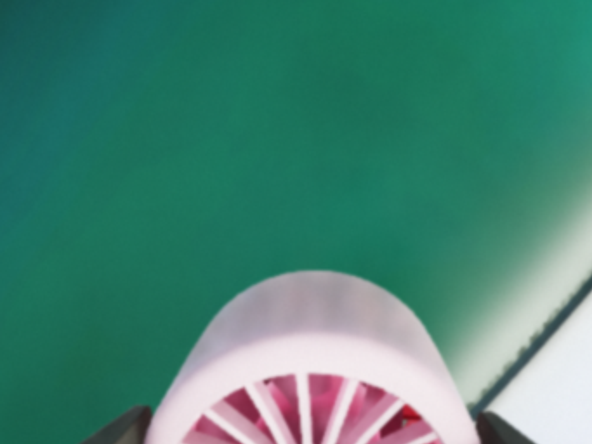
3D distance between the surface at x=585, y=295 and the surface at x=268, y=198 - 5.5 in
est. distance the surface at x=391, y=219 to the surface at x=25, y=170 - 6.7 in
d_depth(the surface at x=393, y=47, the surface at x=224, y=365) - 6.4 in
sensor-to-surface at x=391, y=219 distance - 10.1 in
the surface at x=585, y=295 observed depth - 9.4 in
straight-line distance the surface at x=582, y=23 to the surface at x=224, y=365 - 9.2 in
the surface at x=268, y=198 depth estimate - 10.3 in
